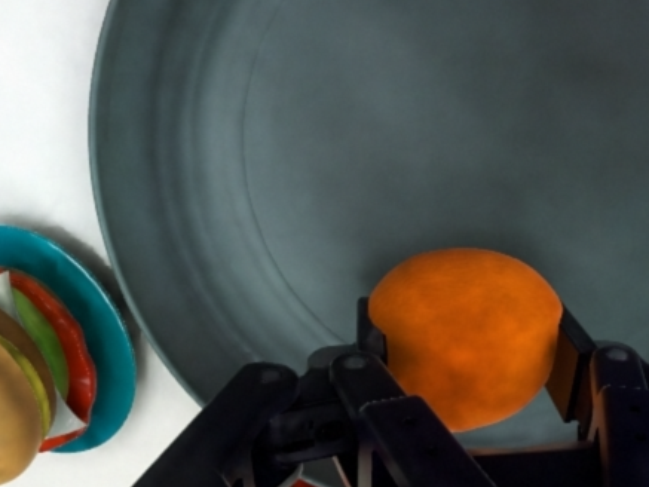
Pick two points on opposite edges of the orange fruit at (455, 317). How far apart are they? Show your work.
Physical span ≈ 5.2 cm
Edge pixels: (401, 263), (535, 396)
Span in pixels = √((535 − 401)² + (396 − 263)²) = 189 px
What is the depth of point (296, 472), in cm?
11.9
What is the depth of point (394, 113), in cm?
17.2
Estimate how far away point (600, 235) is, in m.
0.18
